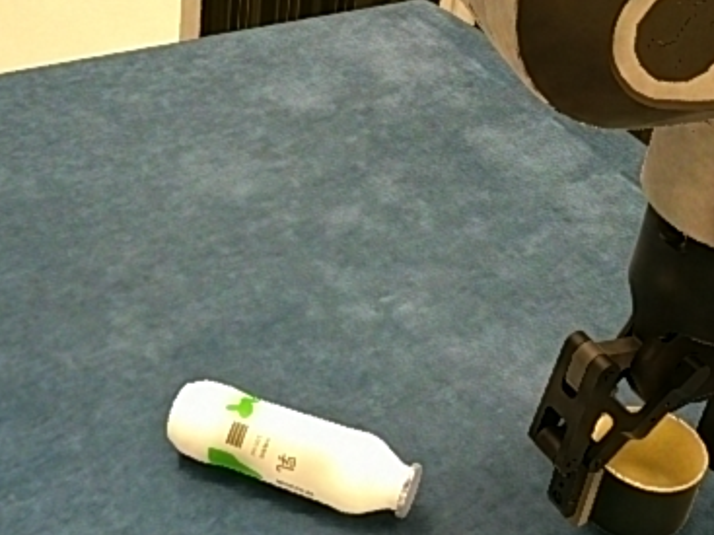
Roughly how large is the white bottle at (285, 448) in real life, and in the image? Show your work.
Actual size ≈ 11.4 cm
Endpoints: (171, 410), (401, 488)
Size in the image = √((401 - 171)² + (488 - 410)²) = 243 px
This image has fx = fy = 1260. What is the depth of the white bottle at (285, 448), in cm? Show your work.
Depth = focal length × actual size / size in the image = 1260 × 11.4 / 243 = 59.1 cm
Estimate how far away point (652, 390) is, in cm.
54.5
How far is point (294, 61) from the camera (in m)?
0.921
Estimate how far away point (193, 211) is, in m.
0.760
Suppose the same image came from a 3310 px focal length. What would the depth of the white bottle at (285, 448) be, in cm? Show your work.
Depth = focal length × actual size / size in the image = 3310 × 11.4 / 243 = 155.3 cm
